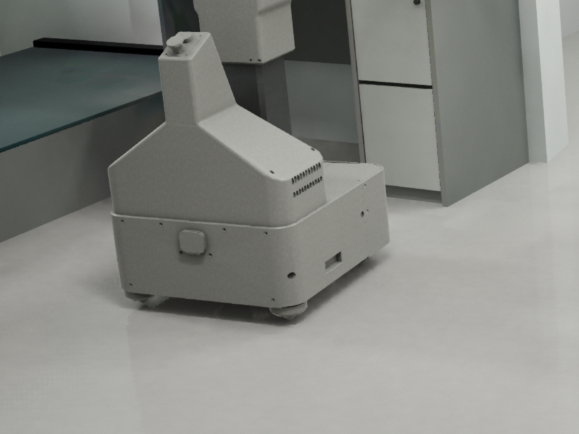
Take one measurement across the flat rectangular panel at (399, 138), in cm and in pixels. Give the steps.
Actual span: about 28.2 cm
Opposite edges: (395, 86), (404, 186)
Span in pixels = sqrt((404 - 395)^2 + (186 - 86)^2) = 100 px
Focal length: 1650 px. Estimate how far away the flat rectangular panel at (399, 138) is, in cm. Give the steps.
Distance = focal length * actual span / span in pixels = 1650 * 28.2 / 100 = 465.3 cm
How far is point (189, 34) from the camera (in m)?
3.651
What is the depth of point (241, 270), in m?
3.677
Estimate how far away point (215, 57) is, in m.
3.681
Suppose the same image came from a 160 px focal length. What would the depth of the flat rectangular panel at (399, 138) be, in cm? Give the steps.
Distance = focal length * actual span / span in pixels = 160 * 28.2 / 100 = 45.1 cm
